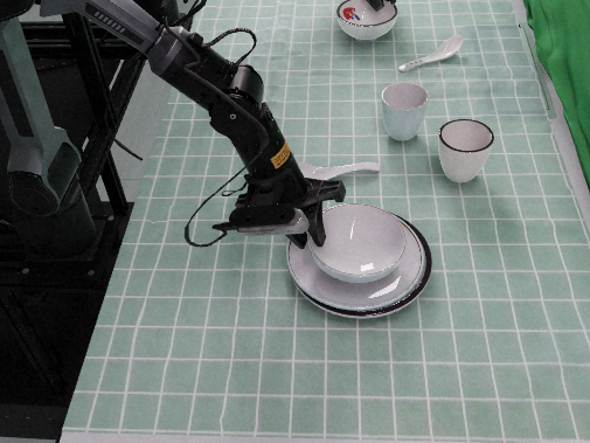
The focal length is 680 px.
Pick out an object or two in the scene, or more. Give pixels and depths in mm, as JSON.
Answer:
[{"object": "white bowl", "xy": [352, 15], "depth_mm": 1313}, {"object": "white plate", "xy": [427, 264], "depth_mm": 873}, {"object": "white cup", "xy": [466, 140], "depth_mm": 1012}, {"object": "white spoon", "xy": [455, 43], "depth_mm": 1237}]

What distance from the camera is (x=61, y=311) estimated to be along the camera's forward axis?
1.388m

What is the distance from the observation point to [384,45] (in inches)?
50.35

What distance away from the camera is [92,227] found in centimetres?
93.8

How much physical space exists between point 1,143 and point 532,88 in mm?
930

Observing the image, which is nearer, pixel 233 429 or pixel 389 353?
pixel 233 429

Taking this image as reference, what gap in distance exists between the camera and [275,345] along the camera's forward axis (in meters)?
0.825

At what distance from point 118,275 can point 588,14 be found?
2.601ft

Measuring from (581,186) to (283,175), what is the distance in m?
0.480

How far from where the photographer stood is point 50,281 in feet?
3.028

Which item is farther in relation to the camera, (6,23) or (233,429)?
(233,429)

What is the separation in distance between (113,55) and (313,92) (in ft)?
1.495

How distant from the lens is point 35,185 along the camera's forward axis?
81.5 centimetres

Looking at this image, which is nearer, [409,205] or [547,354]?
[547,354]

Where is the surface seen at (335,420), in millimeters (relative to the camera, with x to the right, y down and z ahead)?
(46, 222, 752)

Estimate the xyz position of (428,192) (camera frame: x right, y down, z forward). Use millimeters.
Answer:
(196, -43, 998)

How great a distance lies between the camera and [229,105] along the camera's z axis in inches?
28.28

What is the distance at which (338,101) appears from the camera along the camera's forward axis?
3.821 ft
